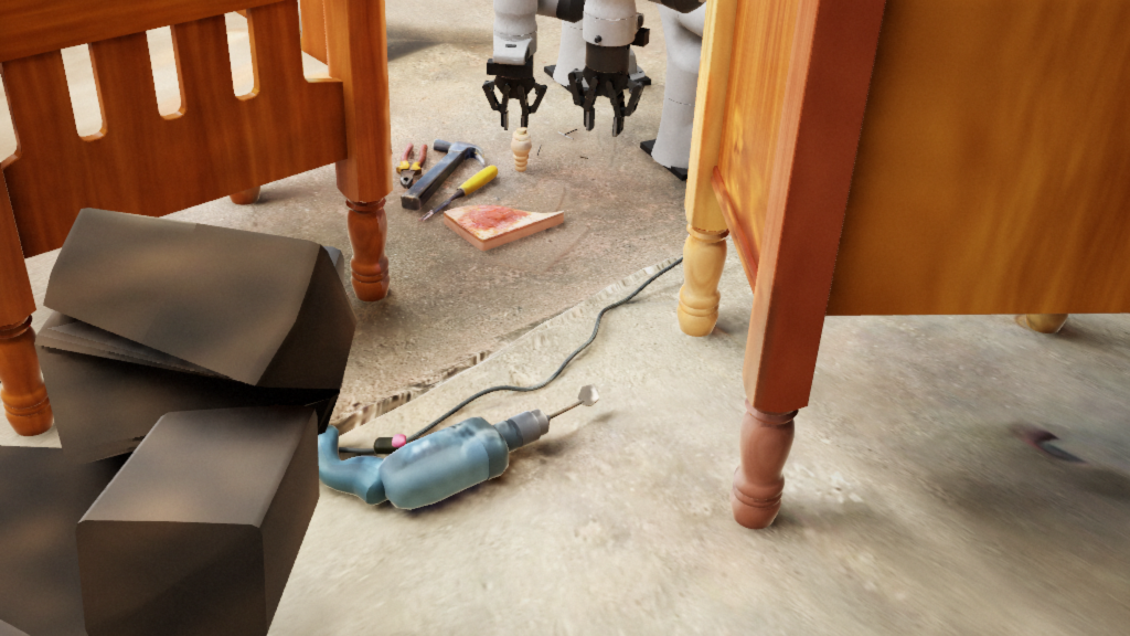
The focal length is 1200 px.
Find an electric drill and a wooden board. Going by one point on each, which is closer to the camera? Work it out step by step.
Electric drill: pixel (418, 467), depth ≈ 152.4 cm
Wooden board: pixel (476, 226), depth ≈ 223.8 cm
Compare the depths: 152.4 < 223.8
Closer to the camera: electric drill
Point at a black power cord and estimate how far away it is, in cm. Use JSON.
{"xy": [523, 389], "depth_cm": 176.0}
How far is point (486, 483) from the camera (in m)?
1.597
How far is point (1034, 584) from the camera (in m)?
1.482
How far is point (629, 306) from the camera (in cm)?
197.1
